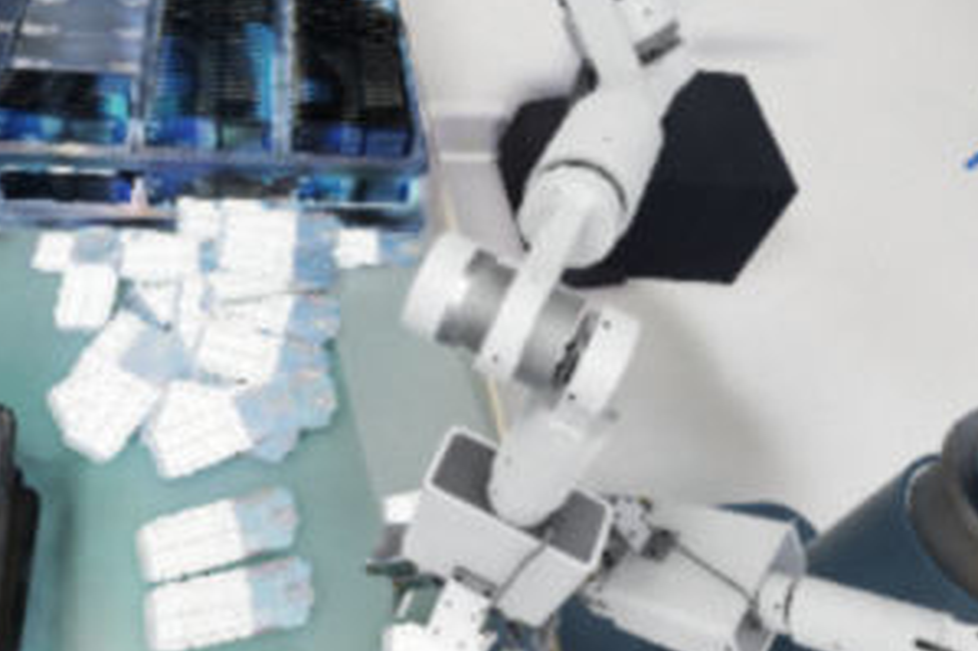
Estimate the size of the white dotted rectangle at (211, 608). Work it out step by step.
Actual size ≈ 7.1 cm
Opposite edges: (153, 620), (251, 601)
Size in the image = √((251 − 153)² + (620 − 601)²) = 100 px
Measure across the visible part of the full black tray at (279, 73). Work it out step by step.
Actual size ≈ 43.6 cm
Opposite edges: (3, 54), (411, 68)
Size in the image = √((411 − 3)² + (68 − 54)²) = 408 px
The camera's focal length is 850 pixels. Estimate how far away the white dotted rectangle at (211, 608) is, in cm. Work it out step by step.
Distance from the camera = focal length × actual size / size in the image = 850 × 7.1 / 100 = 60.4 cm
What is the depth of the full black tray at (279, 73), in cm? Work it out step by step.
Distance from the camera = focal length × actual size / size in the image = 850 × 43.6 / 408 = 90.8 cm
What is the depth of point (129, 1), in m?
1.00
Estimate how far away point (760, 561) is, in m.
0.54
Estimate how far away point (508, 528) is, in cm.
44.1
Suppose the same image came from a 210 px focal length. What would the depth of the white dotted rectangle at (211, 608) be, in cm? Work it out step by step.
Distance from the camera = focal length × actual size / size in the image = 210 × 7.1 / 100 = 14.9 cm
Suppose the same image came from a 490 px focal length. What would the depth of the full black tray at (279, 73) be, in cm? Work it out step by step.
Distance from the camera = focal length × actual size / size in the image = 490 × 43.6 / 408 = 52.4 cm
